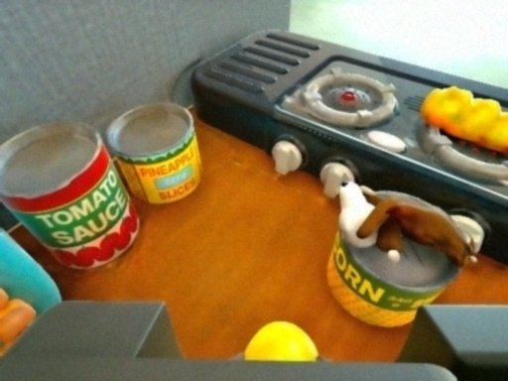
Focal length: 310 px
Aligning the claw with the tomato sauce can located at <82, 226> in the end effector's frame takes 4.8 in to the left and 1.3 in up.
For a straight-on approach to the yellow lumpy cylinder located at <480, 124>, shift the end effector 5.9 in to the right and 3.5 in up.
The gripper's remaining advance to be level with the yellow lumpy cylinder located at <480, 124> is 5.3 in.
